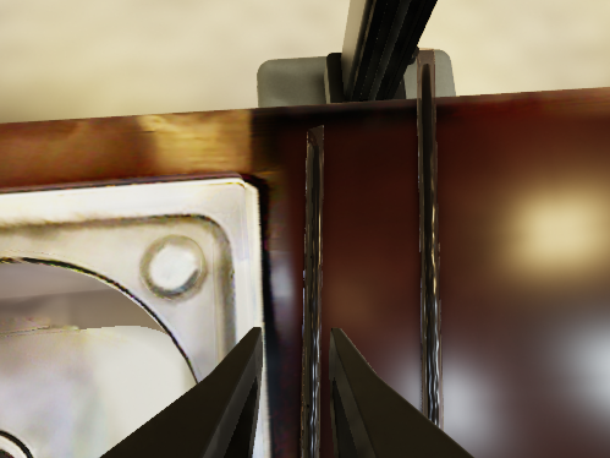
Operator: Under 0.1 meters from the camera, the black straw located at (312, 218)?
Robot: no
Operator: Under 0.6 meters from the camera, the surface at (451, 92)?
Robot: no
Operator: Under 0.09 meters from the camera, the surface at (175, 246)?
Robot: no
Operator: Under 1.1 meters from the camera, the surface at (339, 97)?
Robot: yes
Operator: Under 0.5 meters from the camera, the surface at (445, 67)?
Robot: no
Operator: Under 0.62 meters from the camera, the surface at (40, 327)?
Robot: yes
